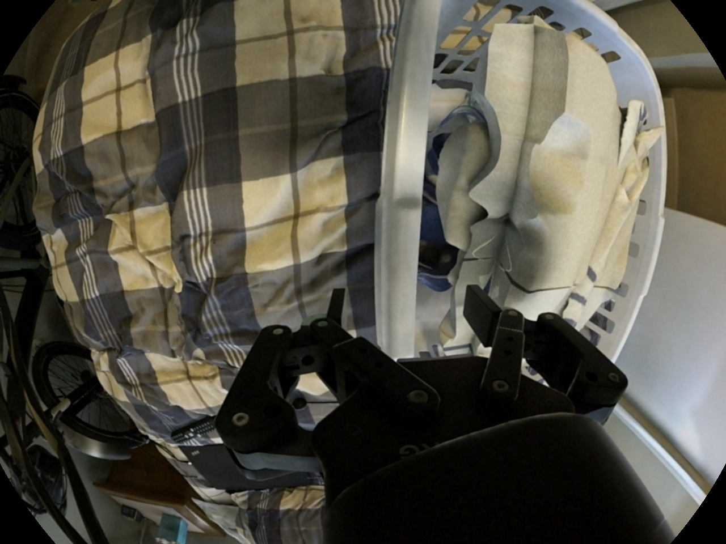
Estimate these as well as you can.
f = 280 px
Q1. Estimate how far from the lens the white towel at (542, 183) is. Measure in metres.
A1. 0.175

Q2. What's the camera's distance to the pillow at (223, 511)? Measure in metres.
A2. 0.669

Q3. Looking at this photo, what's the depth of the wooden nightstand at (147, 473)? Measure in metres.
A3. 0.881

Q4. How far is the wooden nightstand at (147, 473) to the pillow at (223, 511)? Measure in metres.
A4. 0.659

Q5. Distance between the tissue box at (175, 527) and the bike at (113, 448) please
Measure in metres.
A5. 0.540

Q6. depth of the tissue box at (175, 527)
Measure in metres.
A6. 0.716

